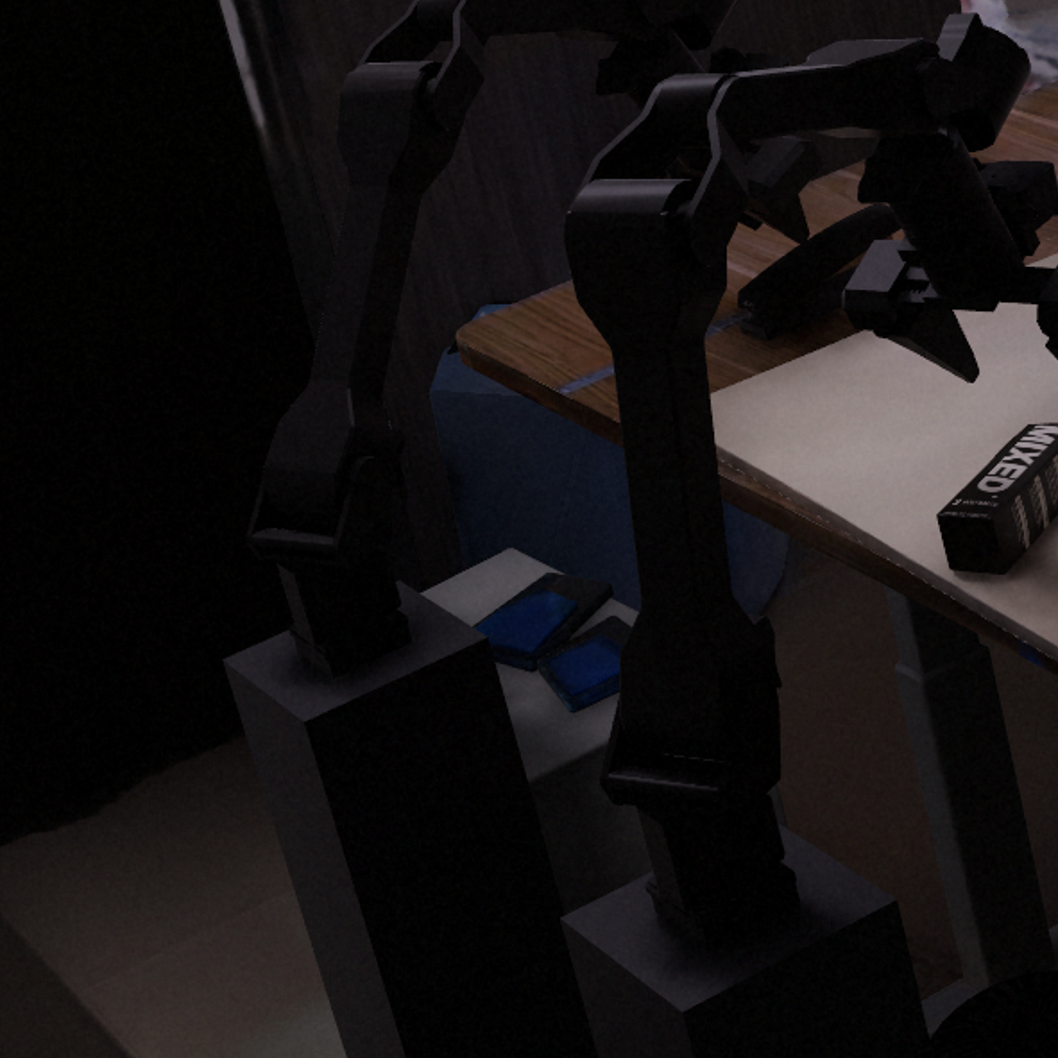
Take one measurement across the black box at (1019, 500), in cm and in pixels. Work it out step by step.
Real size ≈ 5.7 cm
Endpoints: (984, 466), (1046, 527)
Apparent size = √((1046 − 984)² + (527 − 466)²) = 87 px
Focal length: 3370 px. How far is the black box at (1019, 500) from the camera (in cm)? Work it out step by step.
Distance from the camera = focal length × real size ÷ apparent size = 3370 × 5.7 ÷ 87 = 220.8 cm
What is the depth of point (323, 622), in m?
2.258
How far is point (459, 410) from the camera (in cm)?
402.4
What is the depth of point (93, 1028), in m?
3.629
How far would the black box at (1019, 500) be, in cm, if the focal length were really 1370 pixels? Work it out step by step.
Distance from the camera = focal length × real size ÷ apparent size = 1370 × 5.7 ÷ 87 = 89.8 cm
